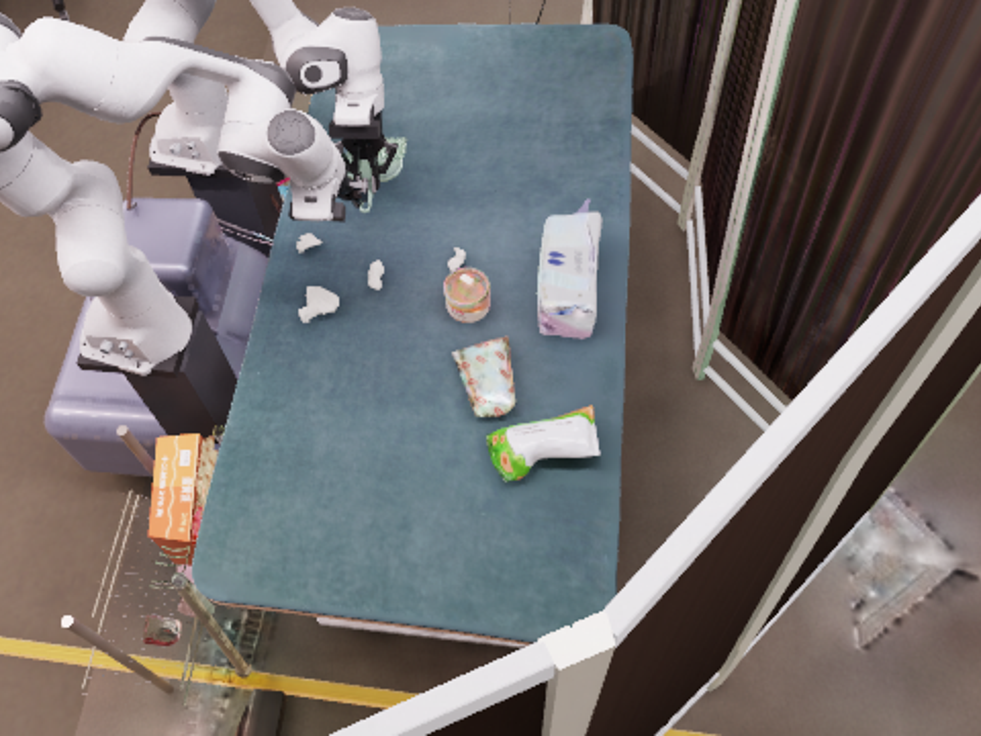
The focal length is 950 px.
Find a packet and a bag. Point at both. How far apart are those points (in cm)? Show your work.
Packet: at (491, 393), depth ~ 166.4 cm
Bag: at (509, 448), depth ~ 160.1 cm
Difference across the image ~ 9.4 cm
Depth difference = 166.4 - 160.1 = 6.3 cm
Distance = sqrt(difference across the image**2 + depth difference**2) = sqrt(9.4**2 + 6.3**2) = 11.3 cm
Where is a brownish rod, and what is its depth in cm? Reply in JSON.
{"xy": [205, 612], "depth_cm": 188.2}
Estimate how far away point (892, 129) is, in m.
1.427
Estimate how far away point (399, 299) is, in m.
1.839
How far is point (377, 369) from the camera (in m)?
1.769
